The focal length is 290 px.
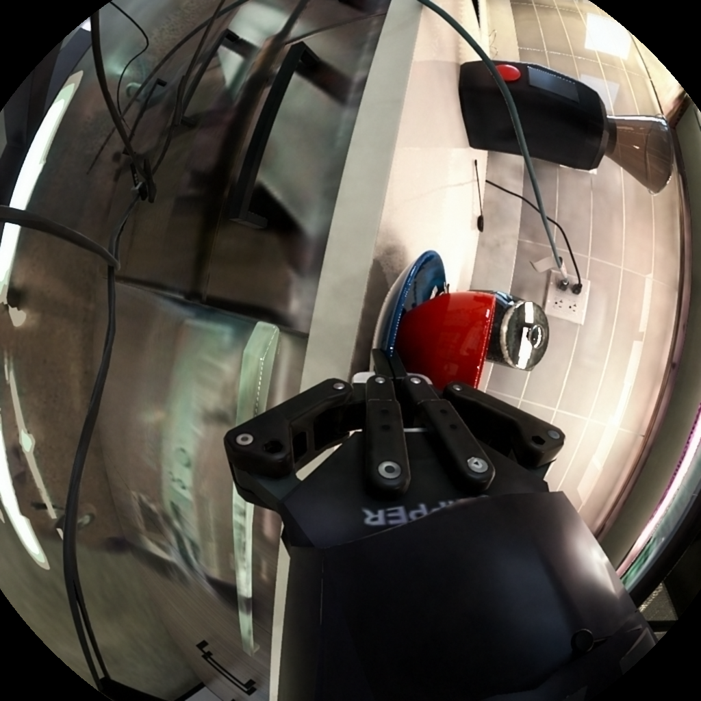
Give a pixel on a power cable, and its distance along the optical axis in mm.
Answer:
(552, 261), 505 mm

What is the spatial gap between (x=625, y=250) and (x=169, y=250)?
974 mm

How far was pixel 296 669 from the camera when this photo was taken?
0.028 meters

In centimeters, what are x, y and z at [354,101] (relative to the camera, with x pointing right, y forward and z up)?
(0.4, 18.9, 21.6)

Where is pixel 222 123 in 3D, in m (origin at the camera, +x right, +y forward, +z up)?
(-0.168, 0.276, 0.298)

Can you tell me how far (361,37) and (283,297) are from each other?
294 mm

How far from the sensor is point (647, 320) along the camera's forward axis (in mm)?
467

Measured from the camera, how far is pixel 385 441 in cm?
8.2

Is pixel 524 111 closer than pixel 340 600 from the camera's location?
No

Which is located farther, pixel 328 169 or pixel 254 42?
pixel 254 42

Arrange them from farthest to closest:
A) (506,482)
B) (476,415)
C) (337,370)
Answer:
(337,370) > (476,415) > (506,482)

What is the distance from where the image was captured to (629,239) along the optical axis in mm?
472

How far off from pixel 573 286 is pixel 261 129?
0.724 meters

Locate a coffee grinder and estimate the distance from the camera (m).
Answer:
[562,131], 0.247 m

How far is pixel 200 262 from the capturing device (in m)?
0.289

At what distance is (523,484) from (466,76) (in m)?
0.488

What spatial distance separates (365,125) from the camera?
0.178 metres

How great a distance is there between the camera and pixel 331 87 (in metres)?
0.199

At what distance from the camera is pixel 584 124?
216 mm
